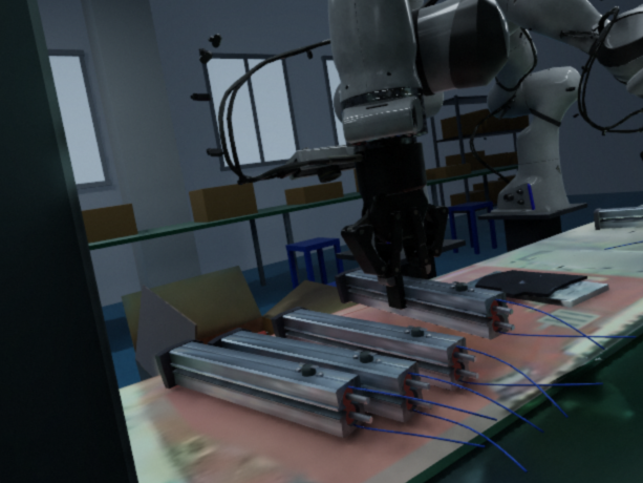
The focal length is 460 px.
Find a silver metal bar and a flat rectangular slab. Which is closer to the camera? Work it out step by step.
Silver metal bar: pixel (425, 300), depth ≈ 47.2 cm
Flat rectangular slab: pixel (572, 291), depth ≈ 55.8 cm
Comparison: 47.2 < 55.8
Closer to the camera: silver metal bar
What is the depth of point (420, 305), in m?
0.486
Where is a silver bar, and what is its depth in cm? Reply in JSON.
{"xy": [266, 377], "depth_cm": 37.5}
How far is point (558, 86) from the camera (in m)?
1.212
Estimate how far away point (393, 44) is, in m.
0.442
